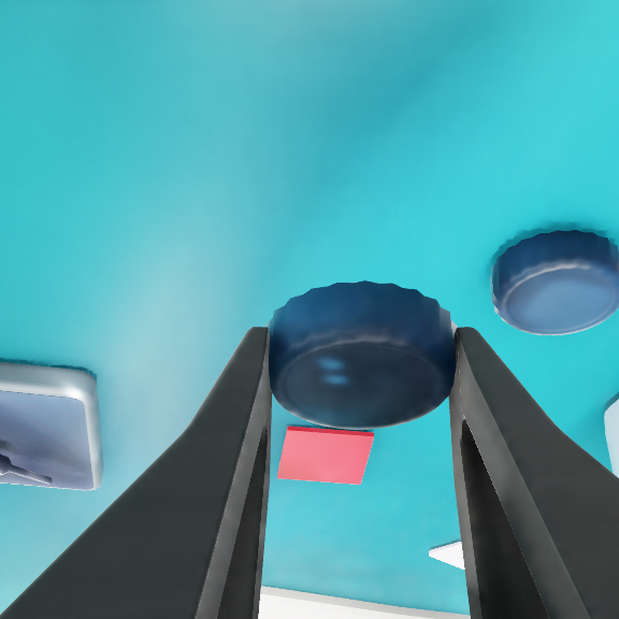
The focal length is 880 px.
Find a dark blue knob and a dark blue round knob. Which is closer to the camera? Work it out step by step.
Dark blue knob: pixel (544, 289), depth: about 21.0 cm
Dark blue round knob: pixel (322, 337), depth: about 13.3 cm
Depths: 13.3 < 21.0
Closer to the camera: dark blue round knob
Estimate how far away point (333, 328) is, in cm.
13.2
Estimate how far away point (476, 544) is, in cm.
12.9
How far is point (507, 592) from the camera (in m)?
0.126
